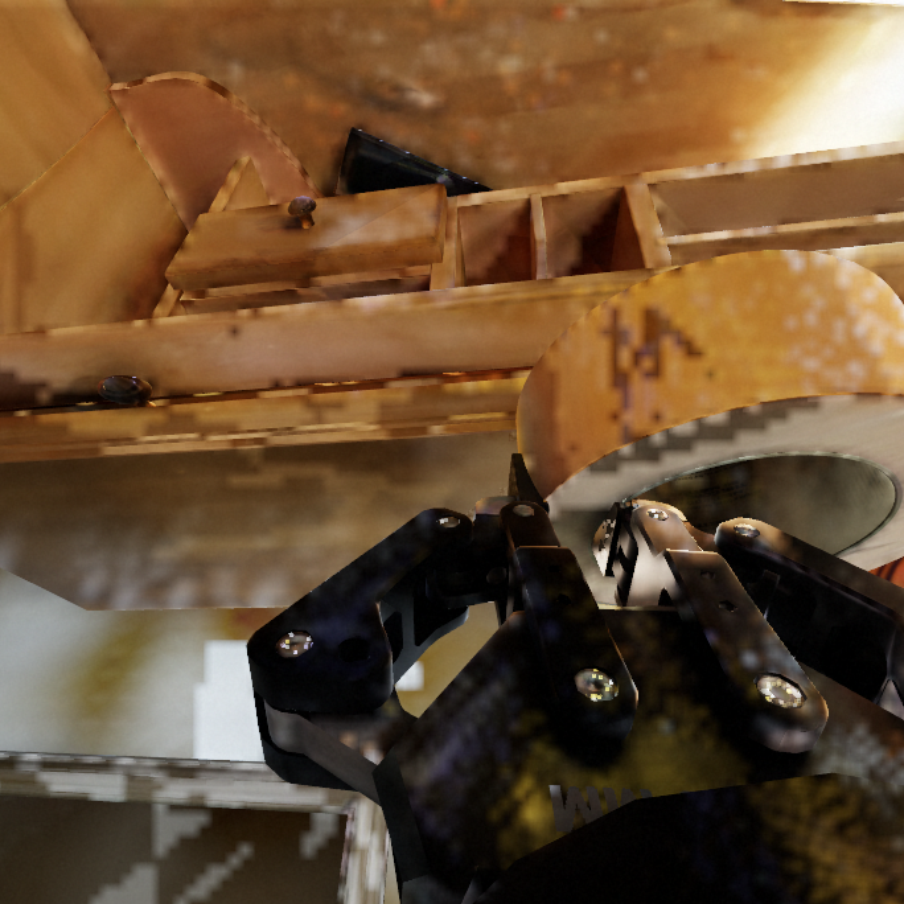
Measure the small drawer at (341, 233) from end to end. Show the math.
Actual size ≈ 21.1 cm
Edge pixels: (177, 251), (446, 222)
Apparent size = √((446 − 177)² + (251 − 222)²) = 271 px
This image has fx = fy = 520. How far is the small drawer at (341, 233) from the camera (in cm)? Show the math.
Distance from the camera = focal length × actual size ÷ apparent size = 520 × 21.1 ÷ 271 = 40.5 cm
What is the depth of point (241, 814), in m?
0.385
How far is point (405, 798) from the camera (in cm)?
6.5
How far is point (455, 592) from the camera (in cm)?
12.3
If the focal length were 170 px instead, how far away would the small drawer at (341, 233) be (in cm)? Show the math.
Distance from the camera = focal length × actual size ÷ apparent size = 170 × 21.1 ÷ 271 = 13.2 cm
